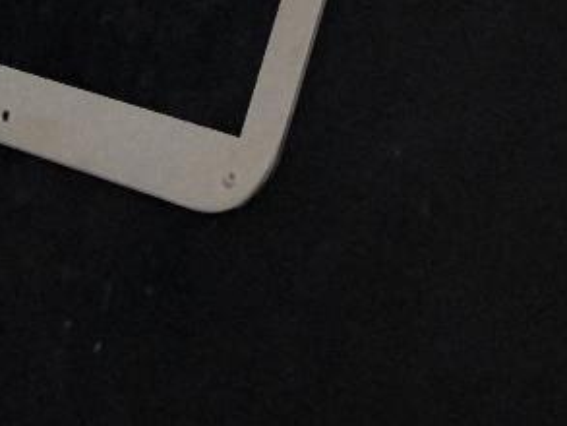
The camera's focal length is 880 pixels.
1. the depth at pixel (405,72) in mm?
313
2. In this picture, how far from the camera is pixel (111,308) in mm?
356
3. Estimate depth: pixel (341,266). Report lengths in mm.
318
